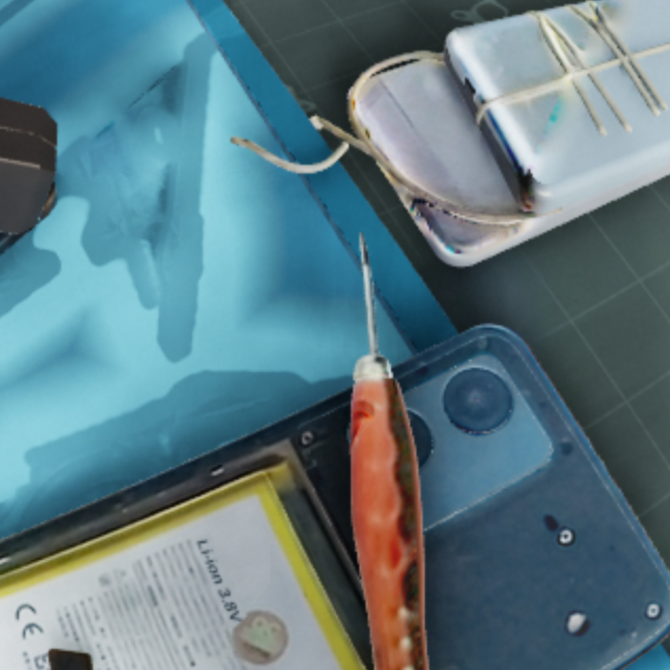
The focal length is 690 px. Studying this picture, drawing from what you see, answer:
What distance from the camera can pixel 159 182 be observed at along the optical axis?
174 mm

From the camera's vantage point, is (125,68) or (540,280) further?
(125,68)

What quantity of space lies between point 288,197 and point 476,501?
3.51 inches

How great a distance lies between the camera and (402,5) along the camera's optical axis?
0.208m

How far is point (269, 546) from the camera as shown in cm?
12.5

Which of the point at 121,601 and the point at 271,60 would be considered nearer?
the point at 121,601

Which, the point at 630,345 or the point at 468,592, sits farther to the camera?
the point at 630,345

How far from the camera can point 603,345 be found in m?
0.158

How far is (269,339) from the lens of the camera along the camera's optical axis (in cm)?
15.6

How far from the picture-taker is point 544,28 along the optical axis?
0.174 metres

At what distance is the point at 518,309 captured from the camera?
0.532 feet

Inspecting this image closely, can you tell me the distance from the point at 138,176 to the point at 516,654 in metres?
0.145

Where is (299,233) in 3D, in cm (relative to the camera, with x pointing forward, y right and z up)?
(16.8, -0.9, 2.5)

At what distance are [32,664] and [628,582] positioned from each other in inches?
4.54

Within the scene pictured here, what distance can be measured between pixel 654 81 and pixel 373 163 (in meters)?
0.084

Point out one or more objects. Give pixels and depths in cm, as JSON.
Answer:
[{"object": "orange screwdriver", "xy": [379, 398], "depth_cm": 12.6}, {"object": "pale lavender phone", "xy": [430, 174], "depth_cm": 16.6}, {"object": "pale blue phone", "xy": [609, 68], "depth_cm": 17.1}]

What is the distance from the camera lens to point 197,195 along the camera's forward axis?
0.172 metres

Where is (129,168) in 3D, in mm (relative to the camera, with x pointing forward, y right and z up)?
(176, -55, 44)
